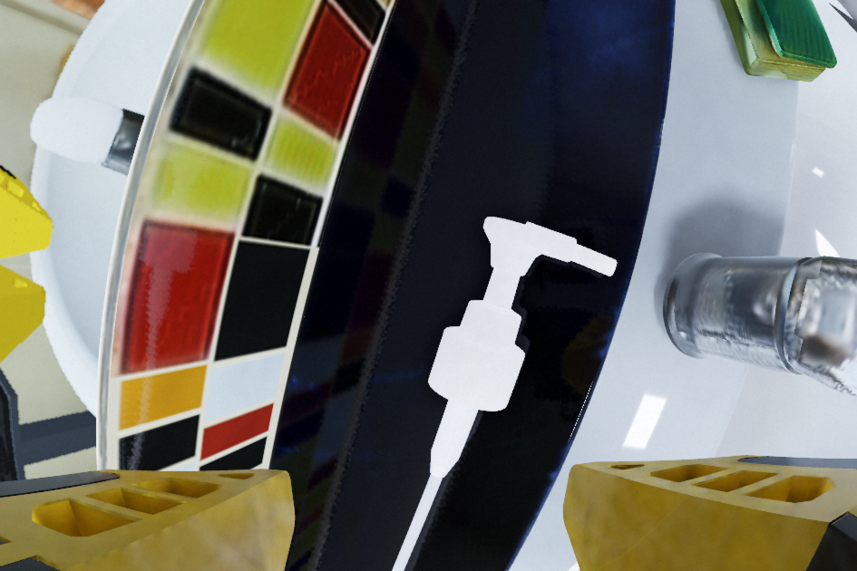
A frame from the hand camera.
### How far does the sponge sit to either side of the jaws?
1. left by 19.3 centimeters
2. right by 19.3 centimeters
2

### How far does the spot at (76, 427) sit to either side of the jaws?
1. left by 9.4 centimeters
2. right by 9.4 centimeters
1

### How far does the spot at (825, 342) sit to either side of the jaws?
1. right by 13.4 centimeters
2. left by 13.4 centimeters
1

